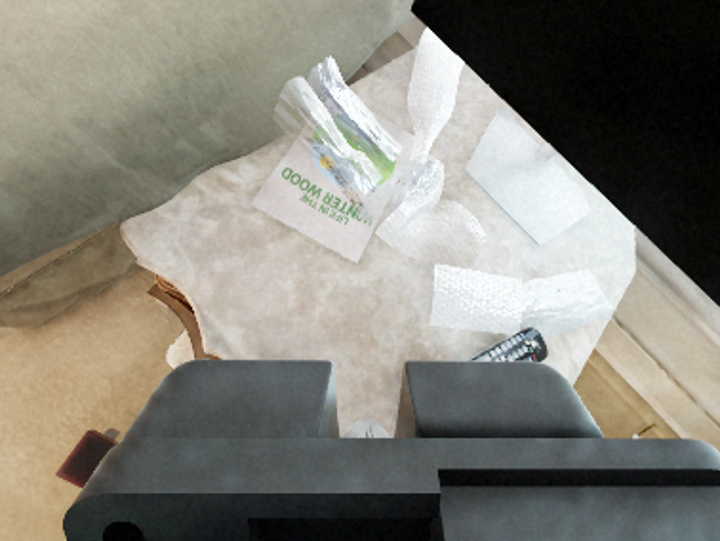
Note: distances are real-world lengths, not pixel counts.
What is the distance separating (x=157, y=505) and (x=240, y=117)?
0.452 m

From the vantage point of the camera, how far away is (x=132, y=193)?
0.404m

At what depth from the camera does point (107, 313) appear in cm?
91.3

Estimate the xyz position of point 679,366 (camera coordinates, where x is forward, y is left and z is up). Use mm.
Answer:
(1043, -860, -235)

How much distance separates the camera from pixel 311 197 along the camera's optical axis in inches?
19.60

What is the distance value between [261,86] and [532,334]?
457 millimetres

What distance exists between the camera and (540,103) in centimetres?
45.9

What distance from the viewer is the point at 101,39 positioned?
332mm

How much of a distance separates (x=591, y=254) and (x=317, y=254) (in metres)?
0.443

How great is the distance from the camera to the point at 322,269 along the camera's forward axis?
0.484 meters

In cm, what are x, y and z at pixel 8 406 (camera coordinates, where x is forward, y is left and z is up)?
(84.1, 68.2, -24.2)

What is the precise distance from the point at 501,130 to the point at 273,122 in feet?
1.292

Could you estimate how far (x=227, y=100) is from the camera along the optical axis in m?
0.401

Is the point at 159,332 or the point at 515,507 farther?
the point at 159,332

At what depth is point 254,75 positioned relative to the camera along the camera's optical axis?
40.5 cm

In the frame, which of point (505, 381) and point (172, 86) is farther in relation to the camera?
point (172, 86)

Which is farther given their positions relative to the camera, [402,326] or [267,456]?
[402,326]
